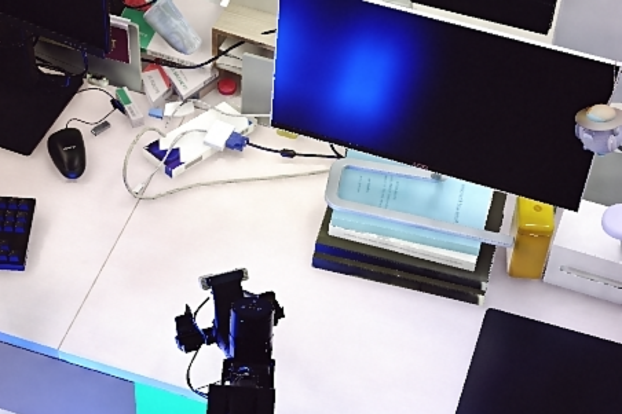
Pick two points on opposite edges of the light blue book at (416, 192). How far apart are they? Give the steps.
Physical size ≈ 24.5 cm
Opposite edges: (342, 176), (486, 208)
Size in the image = √((486 - 342)² + (208 - 176)²) = 148 px
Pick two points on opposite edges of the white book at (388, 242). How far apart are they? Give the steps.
Physical size ≈ 24.8 cm
Opposite edges: (328, 227), (475, 264)
Size in the image = √((475 - 328)² + (264 - 227)²) = 152 px
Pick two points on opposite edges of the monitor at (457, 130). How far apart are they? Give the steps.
Physical size ≈ 51.6 cm
Opposite edges: (272, 83), (591, 165)
Size in the image = √((591 - 272)² + (165 - 83)²) = 329 px
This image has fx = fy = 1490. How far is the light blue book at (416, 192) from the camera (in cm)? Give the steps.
Depth = focal length × physical size / size in the image = 1490 × 24.5 / 148 = 246.7 cm
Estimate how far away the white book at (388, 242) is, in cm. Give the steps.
Depth = focal length × physical size / size in the image = 1490 × 24.8 / 152 = 243.1 cm
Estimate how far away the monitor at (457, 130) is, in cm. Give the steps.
Depth = focal length × physical size / size in the image = 1490 × 51.6 / 329 = 233.7 cm
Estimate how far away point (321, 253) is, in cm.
247.3
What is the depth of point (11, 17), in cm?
247.5
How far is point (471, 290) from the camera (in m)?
2.429
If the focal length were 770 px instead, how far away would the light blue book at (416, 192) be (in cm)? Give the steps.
Depth = focal length × physical size / size in the image = 770 × 24.5 / 148 = 127.5 cm
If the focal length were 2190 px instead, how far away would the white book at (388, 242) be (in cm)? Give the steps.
Depth = focal length × physical size / size in the image = 2190 × 24.8 / 152 = 357.3 cm
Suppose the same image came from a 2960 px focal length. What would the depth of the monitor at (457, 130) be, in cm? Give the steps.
Depth = focal length × physical size / size in the image = 2960 × 51.6 / 329 = 464.2 cm
